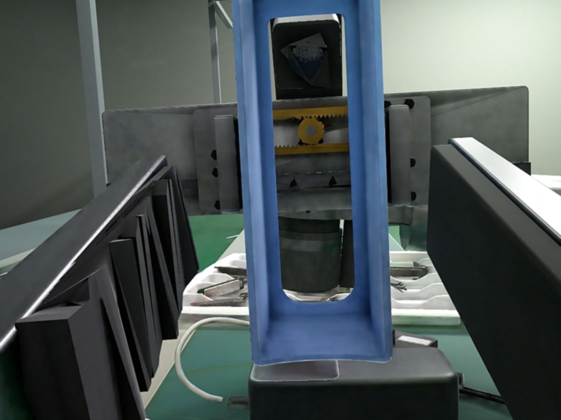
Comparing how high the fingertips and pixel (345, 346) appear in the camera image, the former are higher.
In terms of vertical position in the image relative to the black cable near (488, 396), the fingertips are further up.
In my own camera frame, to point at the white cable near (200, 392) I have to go down.
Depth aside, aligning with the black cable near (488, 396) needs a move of 5.6 inches right and 9.4 inches down.
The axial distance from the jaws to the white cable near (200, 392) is 8.0 inches.
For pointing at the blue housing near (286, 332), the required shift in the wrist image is down.
